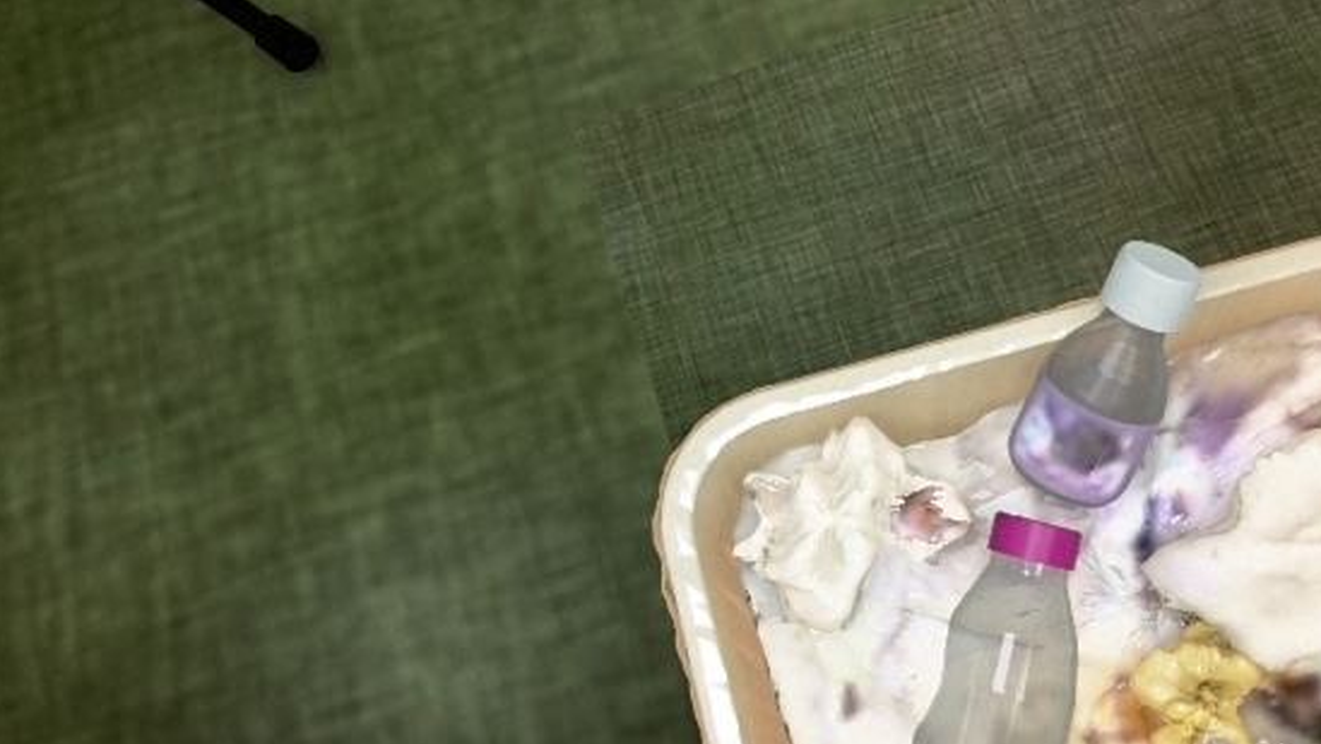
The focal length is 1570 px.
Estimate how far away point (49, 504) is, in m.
1.035
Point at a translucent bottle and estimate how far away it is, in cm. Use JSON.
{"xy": [982, 694], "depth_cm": 58.6}
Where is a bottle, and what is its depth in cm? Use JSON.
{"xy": [1093, 424], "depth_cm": 59.8}
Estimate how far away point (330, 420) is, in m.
1.036
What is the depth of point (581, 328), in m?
1.041
